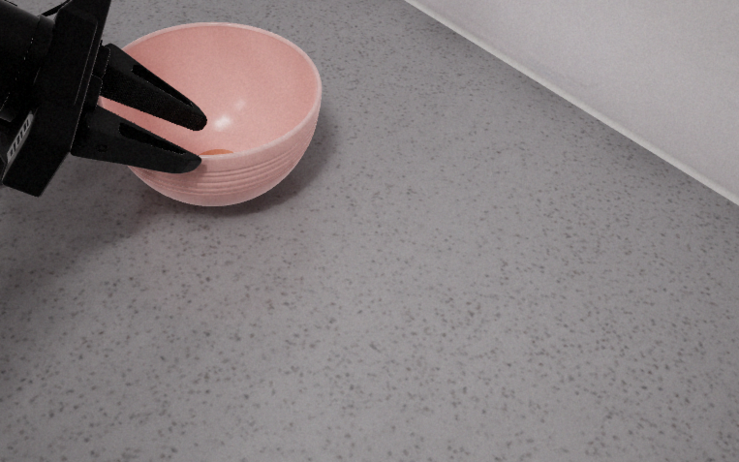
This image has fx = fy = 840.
What's the z-distance of pixel (472, 303) from the camera?
A. 107 centimeters
B. 54 centimeters
B. 54 centimeters
i need the depth for pixel (644, 307)
A. 55 centimeters
B. 13 centimeters
C. 6 centimeters
D. 26 centimeters
A. 55 centimeters
Tell me how far it is between pixel (325, 31) and pixel (570, 273).
A. 71 centimeters
B. 32 centimeters
B. 32 centimeters
Of pixel (325, 31) and pixel (570, 273), which sits deeper in the scene?
A. pixel (325, 31)
B. pixel (570, 273)
A. pixel (325, 31)
Estimate depth: pixel (113, 204).
A. 21 centimeters
B. 97 centimeters
C. 35 centimeters
D. 58 centimeters
D. 58 centimeters
Which of pixel (350, 419) and pixel (591, 236) is at the greater distance from the camera?
A. pixel (350, 419)
B. pixel (591, 236)
B. pixel (591, 236)
What's the straight distance from pixel (350, 419) over to pixel (113, 204)?
A. 12 centimeters
B. 23 centimeters
B. 23 centimeters
